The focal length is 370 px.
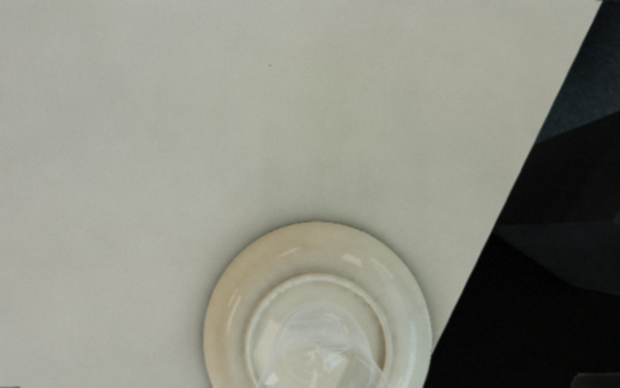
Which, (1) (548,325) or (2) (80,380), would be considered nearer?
(2) (80,380)

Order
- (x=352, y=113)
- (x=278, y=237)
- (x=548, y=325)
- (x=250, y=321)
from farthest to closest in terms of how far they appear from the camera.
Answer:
(x=548, y=325) → (x=352, y=113) → (x=278, y=237) → (x=250, y=321)

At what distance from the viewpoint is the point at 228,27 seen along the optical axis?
0.327m

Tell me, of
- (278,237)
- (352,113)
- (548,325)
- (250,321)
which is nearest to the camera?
(250,321)

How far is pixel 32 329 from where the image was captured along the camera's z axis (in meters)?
0.303

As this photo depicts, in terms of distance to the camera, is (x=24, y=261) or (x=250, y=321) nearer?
(x=250, y=321)

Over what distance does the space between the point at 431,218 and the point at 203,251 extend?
0.191 meters

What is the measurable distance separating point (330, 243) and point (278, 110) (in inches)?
4.87

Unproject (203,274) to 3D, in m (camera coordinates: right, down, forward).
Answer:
(-0.087, 0.067, 0.306)

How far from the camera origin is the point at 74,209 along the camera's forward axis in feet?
1.024

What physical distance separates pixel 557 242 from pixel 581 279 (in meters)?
0.102

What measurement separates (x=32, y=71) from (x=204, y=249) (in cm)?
21.9

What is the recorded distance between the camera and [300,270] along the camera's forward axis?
0.275 m

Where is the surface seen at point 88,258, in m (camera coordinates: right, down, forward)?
(-0.183, 0.053, 0.308)

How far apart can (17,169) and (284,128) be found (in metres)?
0.229

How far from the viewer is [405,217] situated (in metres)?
0.309

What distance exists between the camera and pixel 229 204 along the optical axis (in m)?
0.311

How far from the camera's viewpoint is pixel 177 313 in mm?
303

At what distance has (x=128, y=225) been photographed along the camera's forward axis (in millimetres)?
310

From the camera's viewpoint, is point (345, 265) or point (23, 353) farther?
point (23, 353)

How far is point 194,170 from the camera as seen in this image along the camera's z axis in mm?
315

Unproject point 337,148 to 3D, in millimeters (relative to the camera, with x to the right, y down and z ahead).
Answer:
(23, -38, 315)

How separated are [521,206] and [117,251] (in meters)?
0.434
